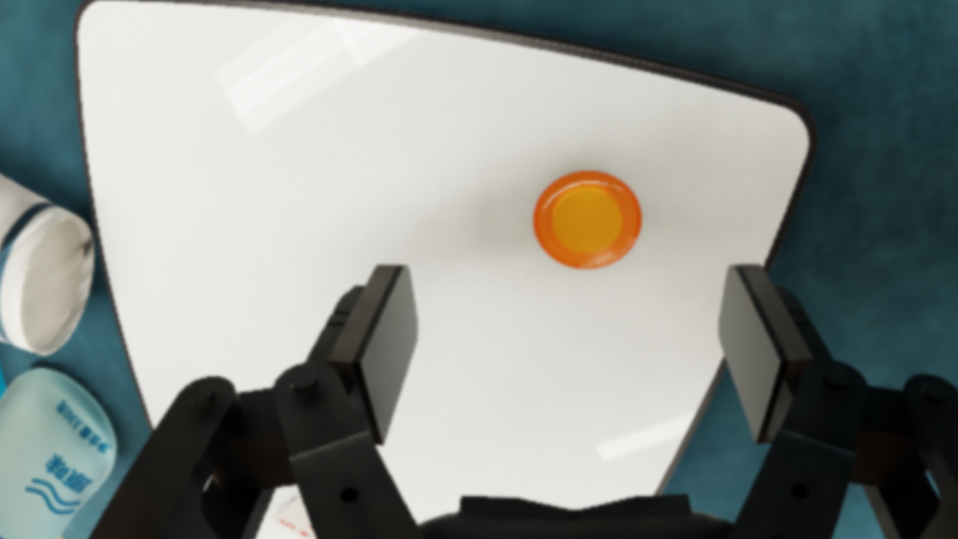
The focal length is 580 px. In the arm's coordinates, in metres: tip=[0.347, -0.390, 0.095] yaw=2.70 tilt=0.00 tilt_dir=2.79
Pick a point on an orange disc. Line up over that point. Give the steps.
Orange disc: pixel (601, 218)
Going straight down, the gripper lands at: (567, 252)
Gap right in the picture ≈ 0.009 m
Gap up in the picture ≈ 0.010 m
Picture right, in the arm's axes = (cos(yaw), sin(yaw)) = (cos(2.70), sin(2.70)) = (-0.904, 0.427)
Picture up, in the arm's axes = (-sin(yaw), cos(yaw)) = (-0.427, -0.904)
Move = gap right × picture right + gap up × picture up = 0.009 × (-0.904, 0.427) + 0.010 × (-0.427, -0.904) = (-0.012, -0.005) m
Target = tip + move = (0.347, -0.390) + (-0.012, -0.005) = (0.335, -0.395) m
Distance to move = √((-0.012)² + (-0.005)²) = 0.013 m
Already lined up (within 0.02 m)? 0.013 < 0.02, so yes
